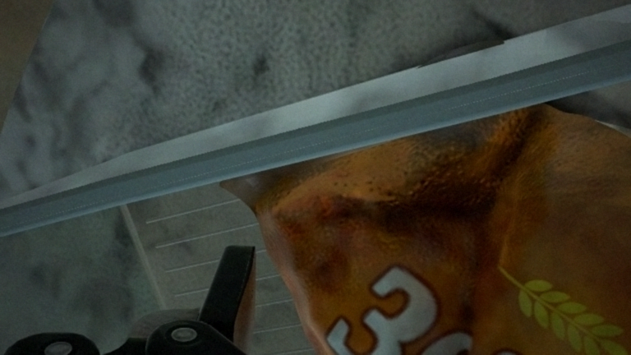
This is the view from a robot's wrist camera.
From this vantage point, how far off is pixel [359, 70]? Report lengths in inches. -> 8.3
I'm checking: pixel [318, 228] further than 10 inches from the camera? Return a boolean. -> False
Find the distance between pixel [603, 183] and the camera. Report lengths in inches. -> 5.0
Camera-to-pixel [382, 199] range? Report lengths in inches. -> 6.0
